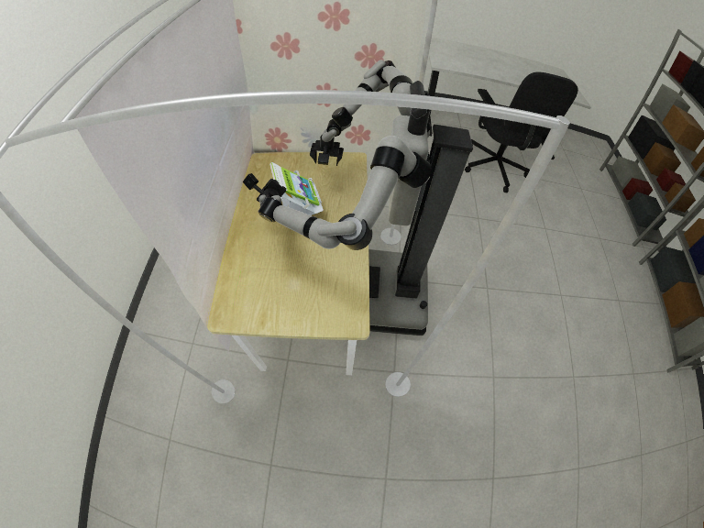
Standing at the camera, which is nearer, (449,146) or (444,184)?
(449,146)

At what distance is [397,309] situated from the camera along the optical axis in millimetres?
1838

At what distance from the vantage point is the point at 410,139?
101.6 centimetres

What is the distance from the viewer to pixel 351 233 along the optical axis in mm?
881

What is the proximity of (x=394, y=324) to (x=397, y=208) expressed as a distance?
30.27 inches

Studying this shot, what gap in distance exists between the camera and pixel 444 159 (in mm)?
1073

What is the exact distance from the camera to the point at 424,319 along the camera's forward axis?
1.81 metres

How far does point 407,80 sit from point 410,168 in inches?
14.96

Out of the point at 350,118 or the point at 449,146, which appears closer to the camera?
the point at 449,146

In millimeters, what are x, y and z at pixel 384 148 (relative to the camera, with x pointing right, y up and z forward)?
(89, 315, 902)

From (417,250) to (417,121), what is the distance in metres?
0.68

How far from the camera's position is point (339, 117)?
47.34 inches

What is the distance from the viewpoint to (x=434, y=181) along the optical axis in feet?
3.82

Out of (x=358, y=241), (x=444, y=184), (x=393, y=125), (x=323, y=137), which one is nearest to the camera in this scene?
(x=358, y=241)

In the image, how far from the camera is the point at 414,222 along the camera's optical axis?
1404 mm

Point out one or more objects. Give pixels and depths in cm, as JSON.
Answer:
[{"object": "green book", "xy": [293, 188], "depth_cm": 129.6}]

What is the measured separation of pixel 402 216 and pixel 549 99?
5.191 feet

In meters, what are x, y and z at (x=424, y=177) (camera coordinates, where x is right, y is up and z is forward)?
(0.215, 0.255, 0.975)
